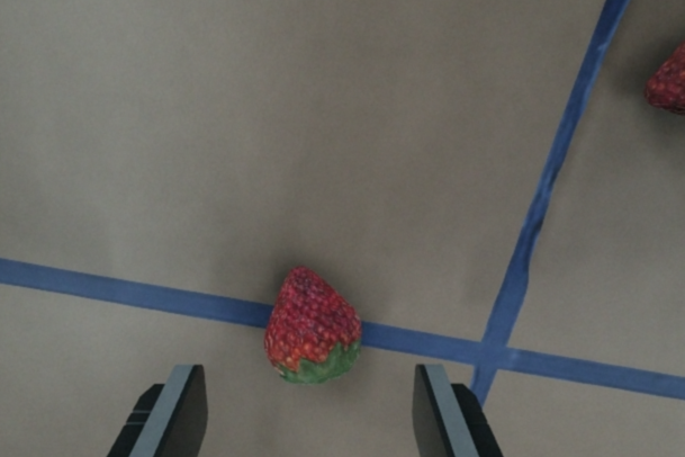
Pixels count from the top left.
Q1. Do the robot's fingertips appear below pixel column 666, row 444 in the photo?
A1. No.

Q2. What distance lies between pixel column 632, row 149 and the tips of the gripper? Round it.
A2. 13 cm.

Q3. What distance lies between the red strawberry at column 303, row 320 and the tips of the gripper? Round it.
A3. 2 cm.

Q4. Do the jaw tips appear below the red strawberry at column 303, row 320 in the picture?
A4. Yes.

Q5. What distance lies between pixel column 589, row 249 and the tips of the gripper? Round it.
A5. 11 cm.

